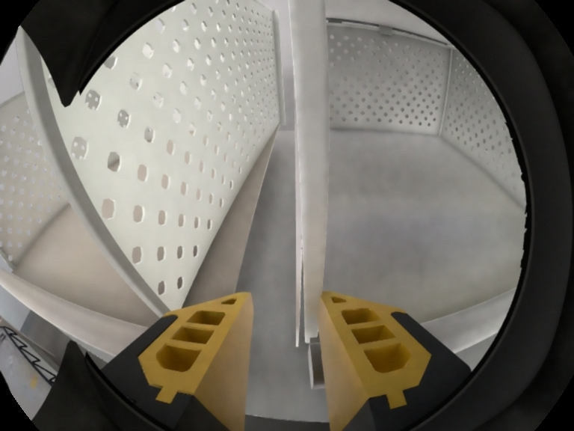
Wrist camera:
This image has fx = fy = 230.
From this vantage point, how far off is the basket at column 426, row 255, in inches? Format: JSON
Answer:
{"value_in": 6}
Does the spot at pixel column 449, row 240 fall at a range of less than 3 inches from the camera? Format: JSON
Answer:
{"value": false}
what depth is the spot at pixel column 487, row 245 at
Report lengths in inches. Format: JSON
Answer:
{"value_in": 6}
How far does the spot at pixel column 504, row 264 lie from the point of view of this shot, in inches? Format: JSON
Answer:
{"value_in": 5}
